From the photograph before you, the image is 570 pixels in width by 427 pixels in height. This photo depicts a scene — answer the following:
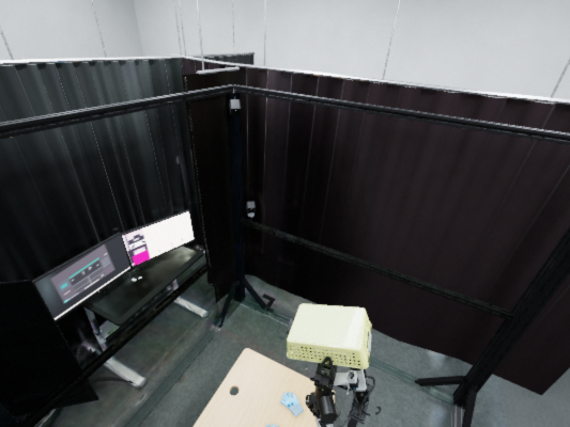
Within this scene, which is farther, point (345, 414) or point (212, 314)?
point (212, 314)

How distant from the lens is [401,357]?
8.033 feet

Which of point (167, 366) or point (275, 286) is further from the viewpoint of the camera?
point (275, 286)

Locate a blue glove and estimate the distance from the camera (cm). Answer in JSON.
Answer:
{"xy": [290, 402], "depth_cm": 151.9}

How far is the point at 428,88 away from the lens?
1622mm

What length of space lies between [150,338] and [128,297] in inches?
30.05

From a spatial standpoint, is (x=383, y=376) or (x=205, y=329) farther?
(x=205, y=329)

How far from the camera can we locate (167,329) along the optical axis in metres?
2.571

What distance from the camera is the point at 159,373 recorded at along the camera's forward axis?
224.2 cm

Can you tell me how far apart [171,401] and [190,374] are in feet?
0.712

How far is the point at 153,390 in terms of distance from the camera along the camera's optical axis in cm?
213.5

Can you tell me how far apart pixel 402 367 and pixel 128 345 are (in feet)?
7.527

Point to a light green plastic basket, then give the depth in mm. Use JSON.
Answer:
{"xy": [344, 330], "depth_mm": 1010}

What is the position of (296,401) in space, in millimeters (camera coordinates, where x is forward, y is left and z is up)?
(1525, -63, -1002)

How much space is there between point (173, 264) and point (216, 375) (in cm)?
93.2

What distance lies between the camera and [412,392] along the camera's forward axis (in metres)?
2.205

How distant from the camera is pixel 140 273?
6.969 ft

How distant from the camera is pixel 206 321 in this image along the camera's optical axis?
2.656m

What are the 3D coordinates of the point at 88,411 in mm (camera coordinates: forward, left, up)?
(1999, 1360, -1370)
